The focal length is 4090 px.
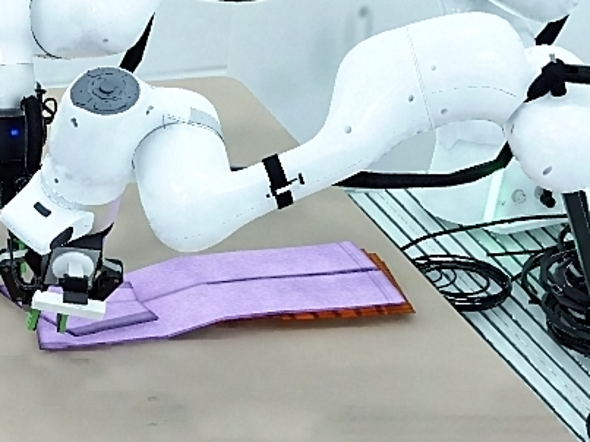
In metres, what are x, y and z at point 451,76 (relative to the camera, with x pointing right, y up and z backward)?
(0.159, 0.147, -4.157)

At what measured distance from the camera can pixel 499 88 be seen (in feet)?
13.67

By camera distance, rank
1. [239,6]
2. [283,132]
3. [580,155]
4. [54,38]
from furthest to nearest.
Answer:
1. [239,6]
2. [283,132]
3. [54,38]
4. [580,155]

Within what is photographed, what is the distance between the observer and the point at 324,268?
4.59 meters

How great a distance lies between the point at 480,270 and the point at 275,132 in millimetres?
302

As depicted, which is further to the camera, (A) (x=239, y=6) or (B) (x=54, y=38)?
(A) (x=239, y=6)

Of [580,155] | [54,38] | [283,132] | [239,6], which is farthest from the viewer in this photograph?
[239,6]

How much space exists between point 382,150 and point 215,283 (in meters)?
0.43

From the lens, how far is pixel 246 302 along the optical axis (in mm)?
4491

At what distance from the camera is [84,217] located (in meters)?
4.20

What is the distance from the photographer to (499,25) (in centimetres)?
418.1

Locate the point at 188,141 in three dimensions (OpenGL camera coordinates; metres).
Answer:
(-0.109, 0.081, -4.155)

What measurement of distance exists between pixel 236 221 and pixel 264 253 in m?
0.47

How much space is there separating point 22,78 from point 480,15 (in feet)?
1.84

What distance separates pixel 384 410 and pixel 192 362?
221 millimetres

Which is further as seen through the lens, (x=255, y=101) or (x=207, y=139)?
(x=255, y=101)

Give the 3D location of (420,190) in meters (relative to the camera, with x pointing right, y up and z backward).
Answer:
(0.160, 0.038, -5.188)

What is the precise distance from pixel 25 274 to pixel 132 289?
130mm

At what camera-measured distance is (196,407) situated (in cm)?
430.8

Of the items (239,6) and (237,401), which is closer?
(237,401)

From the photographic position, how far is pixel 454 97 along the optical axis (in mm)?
4165

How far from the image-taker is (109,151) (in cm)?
414.5

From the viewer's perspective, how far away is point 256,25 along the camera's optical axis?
639.5 centimetres
